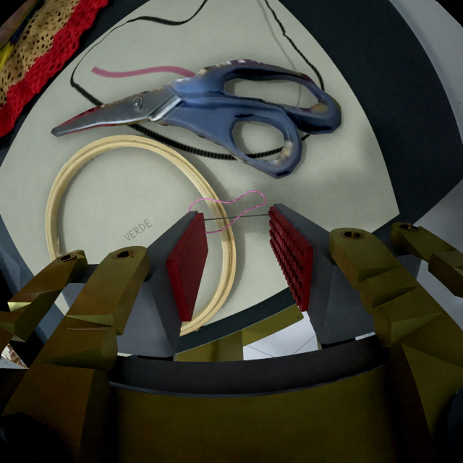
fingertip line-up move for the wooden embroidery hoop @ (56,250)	Left by 15 cm, down by 2 cm
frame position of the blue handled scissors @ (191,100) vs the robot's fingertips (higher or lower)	Higher
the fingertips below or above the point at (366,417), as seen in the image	Above
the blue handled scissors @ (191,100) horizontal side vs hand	Left
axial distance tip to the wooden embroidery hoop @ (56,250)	2 cm
